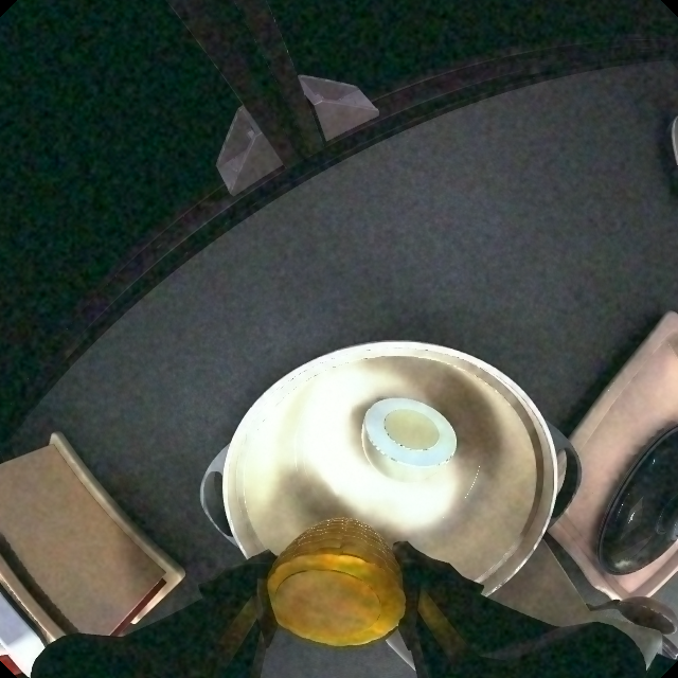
> Q: distance between the surface at (405, 184) and the surface at (364, 607)? Spell it out.
Sixteen centimetres.
> If you stretched a string from the round disc @ (390, 424) straight to the yellow ribbed dome @ (344, 565), how long would it be? Spell it out.
Six centimetres.
> Identify the one closer to the camera: the yellow ribbed dome @ (344, 565) or the round disc @ (390, 424).
The yellow ribbed dome.
> Which is nearest the camera out of the surface at (405, 184) and the surface at (364, 607)?
The surface at (364, 607).
